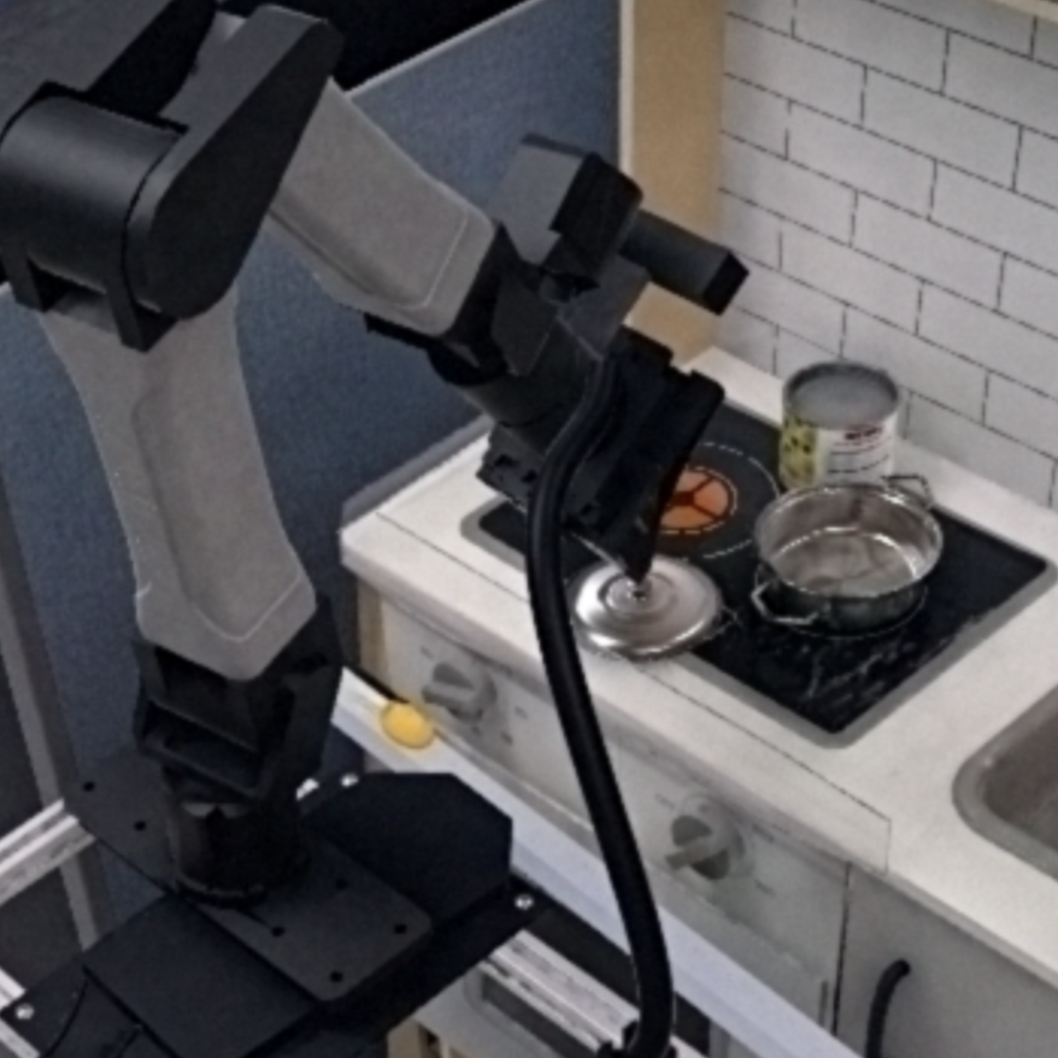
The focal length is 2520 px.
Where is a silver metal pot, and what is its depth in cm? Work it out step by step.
Location: (826, 562)
Endpoints: (761, 562), (942, 545)
Size in pixels = √((942 − 761)² + (562 − 545)²) = 182 px
Actual size ≈ 9.6 cm
Depth = focal length × actual size / size in pixels = 2520 × 9.6 / 182 = 132.9 cm
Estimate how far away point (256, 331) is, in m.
1.576
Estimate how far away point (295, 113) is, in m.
0.923
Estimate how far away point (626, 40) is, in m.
1.370
